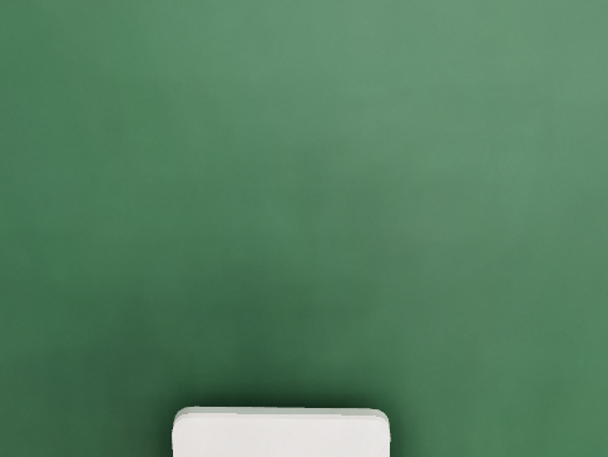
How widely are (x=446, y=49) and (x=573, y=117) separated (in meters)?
0.01

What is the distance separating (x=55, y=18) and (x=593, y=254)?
57 millimetres

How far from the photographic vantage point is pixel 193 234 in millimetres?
100

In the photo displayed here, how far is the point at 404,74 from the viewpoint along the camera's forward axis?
9.4 centimetres

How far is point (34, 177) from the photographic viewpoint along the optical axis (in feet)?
0.32

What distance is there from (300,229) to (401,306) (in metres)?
0.01

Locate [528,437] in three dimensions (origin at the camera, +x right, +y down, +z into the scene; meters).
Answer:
(0.025, 0.023, 0.108)

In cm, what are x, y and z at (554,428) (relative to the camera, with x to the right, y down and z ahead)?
(2.7, 2.2, 10.8)

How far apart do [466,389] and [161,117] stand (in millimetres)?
43

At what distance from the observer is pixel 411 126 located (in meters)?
0.10

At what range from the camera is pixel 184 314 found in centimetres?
10.3

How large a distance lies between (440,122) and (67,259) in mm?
40

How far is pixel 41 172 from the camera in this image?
0.10m

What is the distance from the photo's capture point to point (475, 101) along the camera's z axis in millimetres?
95

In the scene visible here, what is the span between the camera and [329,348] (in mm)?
104

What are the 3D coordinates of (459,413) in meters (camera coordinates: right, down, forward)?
(0.017, 0.020, 0.107)

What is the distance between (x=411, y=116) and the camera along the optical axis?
0.313 ft
